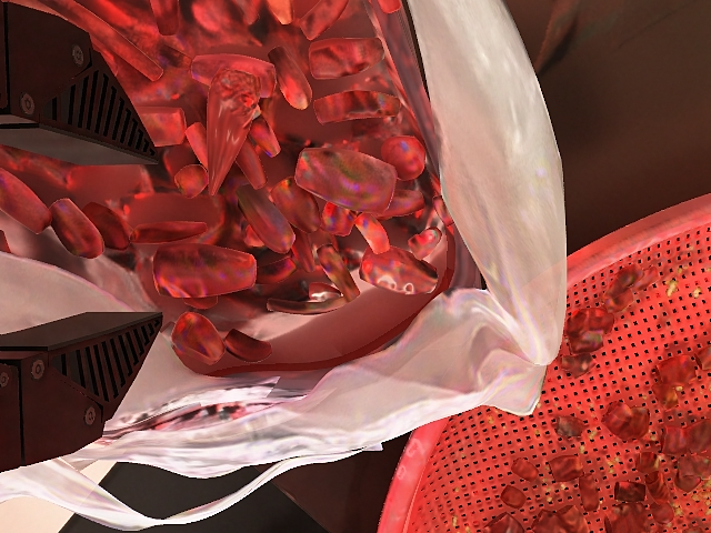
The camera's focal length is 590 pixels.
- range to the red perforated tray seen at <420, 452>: 310 millimeters
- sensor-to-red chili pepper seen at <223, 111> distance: 243 millimeters
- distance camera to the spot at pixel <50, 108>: 142 millimeters
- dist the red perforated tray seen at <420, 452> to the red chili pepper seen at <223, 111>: 196 millimeters
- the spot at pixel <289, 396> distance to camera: 264 millimeters
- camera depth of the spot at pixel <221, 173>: 247 millimeters
